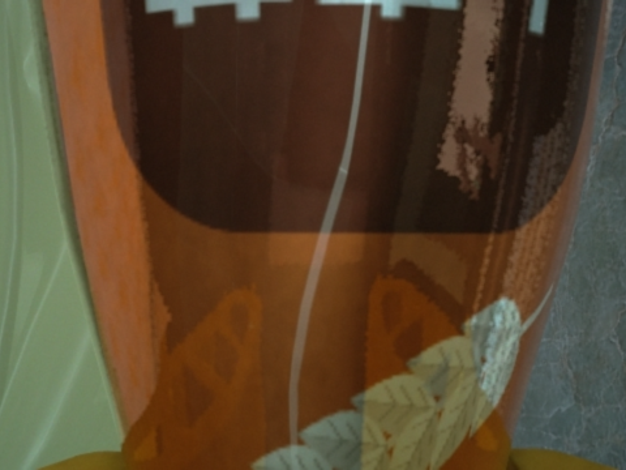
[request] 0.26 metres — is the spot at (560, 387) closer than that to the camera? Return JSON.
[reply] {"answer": false}
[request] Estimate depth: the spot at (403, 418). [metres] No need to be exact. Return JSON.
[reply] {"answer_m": 0.07}
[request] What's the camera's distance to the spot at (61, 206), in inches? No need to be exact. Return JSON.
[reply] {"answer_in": 3}
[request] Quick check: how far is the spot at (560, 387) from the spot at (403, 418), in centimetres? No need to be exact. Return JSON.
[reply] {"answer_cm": 32}
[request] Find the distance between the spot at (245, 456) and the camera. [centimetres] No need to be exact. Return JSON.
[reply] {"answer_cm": 7}
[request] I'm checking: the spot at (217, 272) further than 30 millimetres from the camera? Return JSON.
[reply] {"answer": true}
